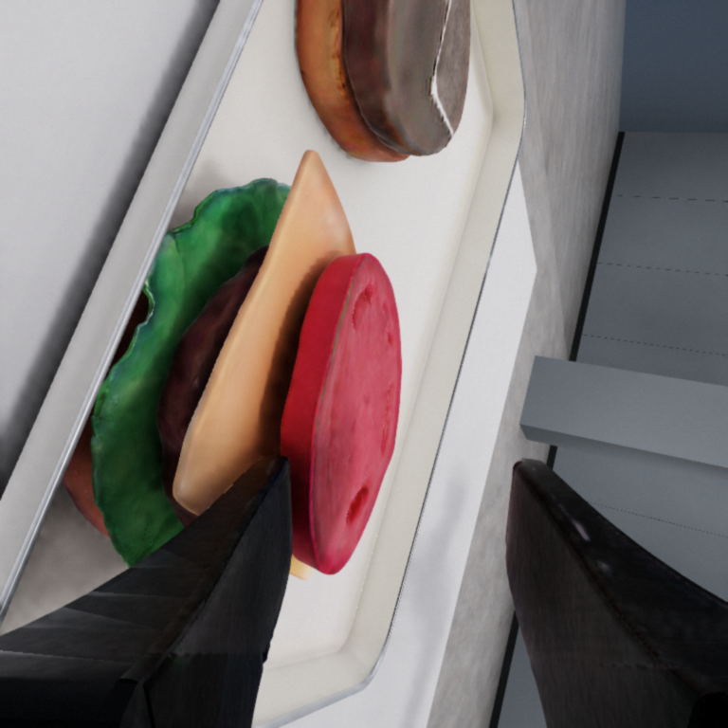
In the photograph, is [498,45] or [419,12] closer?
[419,12]

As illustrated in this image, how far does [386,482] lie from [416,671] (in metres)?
0.251

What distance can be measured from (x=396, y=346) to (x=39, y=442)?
0.337 feet

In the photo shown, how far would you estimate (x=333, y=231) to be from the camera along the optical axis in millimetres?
153

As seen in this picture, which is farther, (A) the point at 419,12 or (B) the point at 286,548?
(A) the point at 419,12

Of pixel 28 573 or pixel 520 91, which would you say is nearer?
pixel 28 573

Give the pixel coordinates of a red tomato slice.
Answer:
[343, 343]

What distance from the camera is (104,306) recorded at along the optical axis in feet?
0.417

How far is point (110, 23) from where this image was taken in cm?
13.4

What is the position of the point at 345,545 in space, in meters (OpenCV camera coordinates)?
(-0.005, 0.048, 0.157)

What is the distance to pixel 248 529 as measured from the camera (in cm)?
9.1

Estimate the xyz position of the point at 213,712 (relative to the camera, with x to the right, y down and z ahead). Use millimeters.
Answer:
(-19, 43, 74)

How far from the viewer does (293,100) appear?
0.648 ft

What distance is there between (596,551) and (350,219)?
7.46 inches

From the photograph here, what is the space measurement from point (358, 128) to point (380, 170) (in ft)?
0.183

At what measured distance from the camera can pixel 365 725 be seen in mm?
395

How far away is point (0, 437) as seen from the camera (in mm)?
127

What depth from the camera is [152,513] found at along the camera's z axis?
13.7 cm
